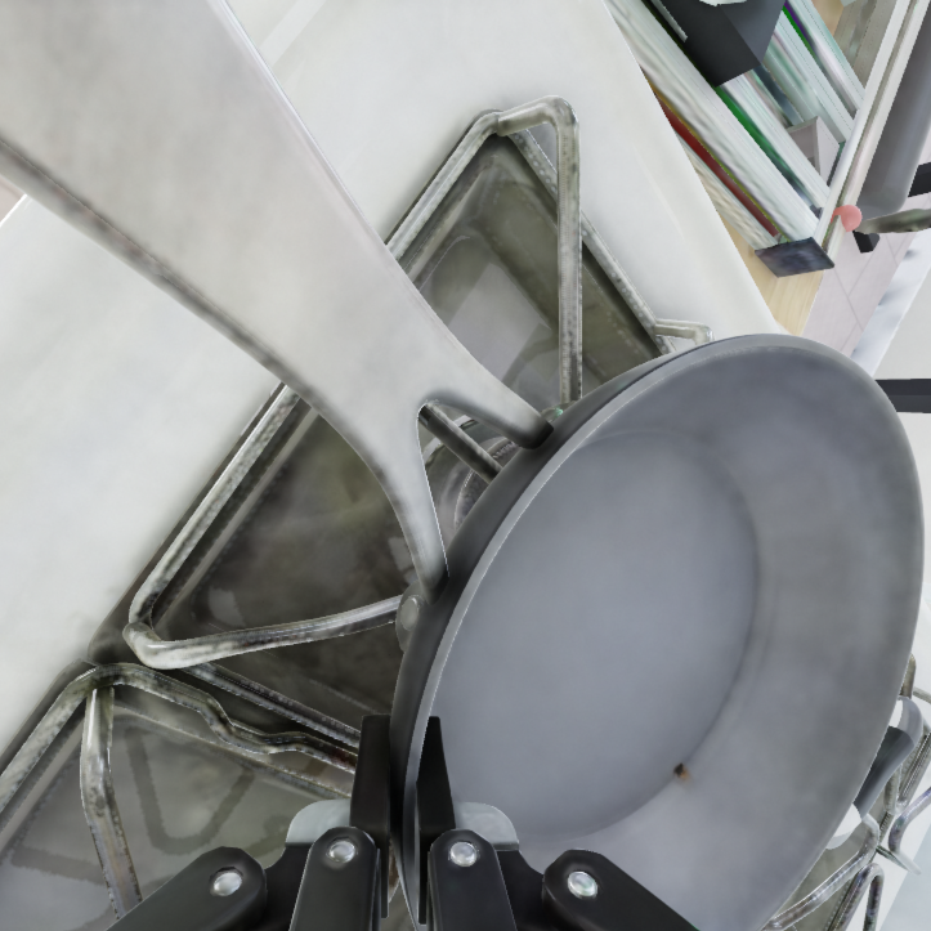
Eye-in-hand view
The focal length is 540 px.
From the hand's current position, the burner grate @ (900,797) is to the right.
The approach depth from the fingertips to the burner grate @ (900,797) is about 0.204 m.
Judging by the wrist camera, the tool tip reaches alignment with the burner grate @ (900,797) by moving down.
